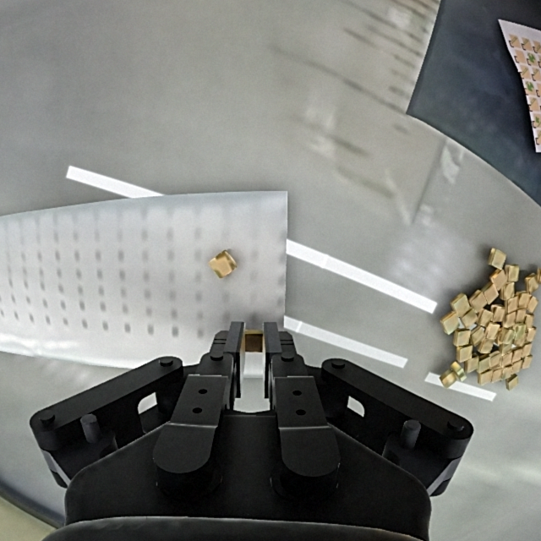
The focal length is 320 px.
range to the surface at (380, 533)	1.0 inches.
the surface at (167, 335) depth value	6.7 inches.
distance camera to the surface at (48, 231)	6.0 inches.
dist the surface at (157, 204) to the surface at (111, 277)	2.0 inches.
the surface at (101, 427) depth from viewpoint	3.0 inches.
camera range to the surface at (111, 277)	6.4 inches.
